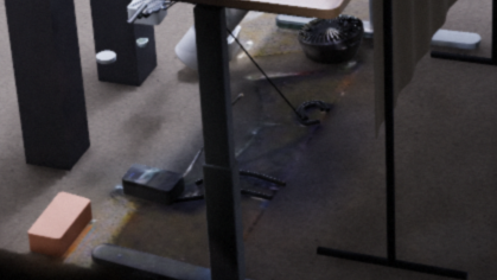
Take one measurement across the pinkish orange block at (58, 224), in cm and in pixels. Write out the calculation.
Actual size: about 11.4 cm
Edges: (44, 212), (76, 238)
Size in the image = sqrt((76 - 44)^2 + (238 - 212)^2) = 41 px
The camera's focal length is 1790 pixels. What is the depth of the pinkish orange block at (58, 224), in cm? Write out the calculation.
Distance = focal length * actual size / size in the image = 1790 * 11.4 / 41 = 497.7 cm
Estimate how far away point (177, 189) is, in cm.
494.9
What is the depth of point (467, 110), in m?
5.27
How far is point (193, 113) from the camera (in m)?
5.36
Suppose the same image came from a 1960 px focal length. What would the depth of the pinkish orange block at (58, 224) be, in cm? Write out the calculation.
Distance = focal length * actual size / size in the image = 1960 * 11.4 / 41 = 545.0 cm
